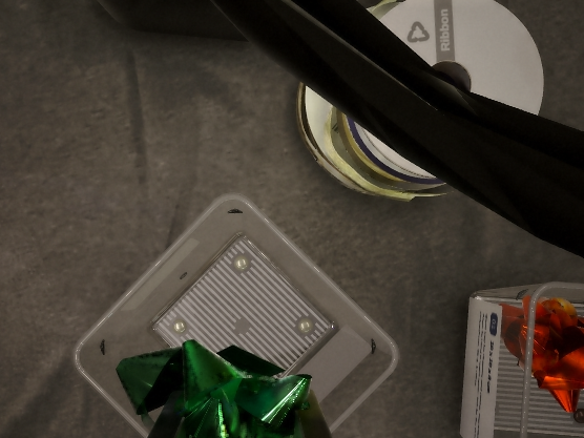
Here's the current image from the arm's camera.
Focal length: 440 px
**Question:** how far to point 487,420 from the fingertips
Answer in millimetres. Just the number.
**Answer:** 148

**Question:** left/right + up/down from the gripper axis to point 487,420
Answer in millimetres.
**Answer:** right by 116, down by 33

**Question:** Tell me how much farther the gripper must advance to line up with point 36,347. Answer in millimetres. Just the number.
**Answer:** 139

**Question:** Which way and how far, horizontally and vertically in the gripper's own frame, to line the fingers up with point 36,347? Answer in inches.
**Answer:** left by 4.9, down by 0.4

